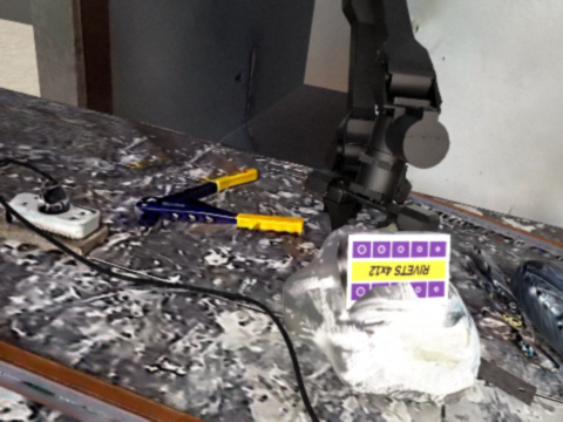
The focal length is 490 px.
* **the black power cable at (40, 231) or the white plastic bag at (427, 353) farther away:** The black power cable
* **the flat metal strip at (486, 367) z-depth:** 536 mm
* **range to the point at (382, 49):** 615 mm
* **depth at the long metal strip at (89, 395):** 432 mm
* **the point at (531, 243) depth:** 793 mm
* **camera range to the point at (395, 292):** 492 mm
